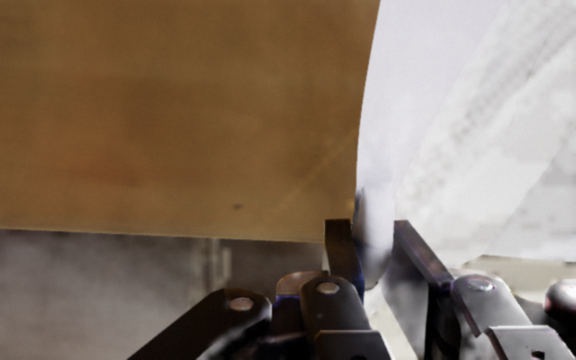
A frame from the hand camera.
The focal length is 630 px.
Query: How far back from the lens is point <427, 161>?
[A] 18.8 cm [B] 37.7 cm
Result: A
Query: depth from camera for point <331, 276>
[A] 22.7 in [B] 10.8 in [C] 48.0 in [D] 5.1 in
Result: D
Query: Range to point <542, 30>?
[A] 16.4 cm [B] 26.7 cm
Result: A
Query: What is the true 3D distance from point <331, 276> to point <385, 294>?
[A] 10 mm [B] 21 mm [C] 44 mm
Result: C
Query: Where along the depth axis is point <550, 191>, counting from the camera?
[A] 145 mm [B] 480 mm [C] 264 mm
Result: C
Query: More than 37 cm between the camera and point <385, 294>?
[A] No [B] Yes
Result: A
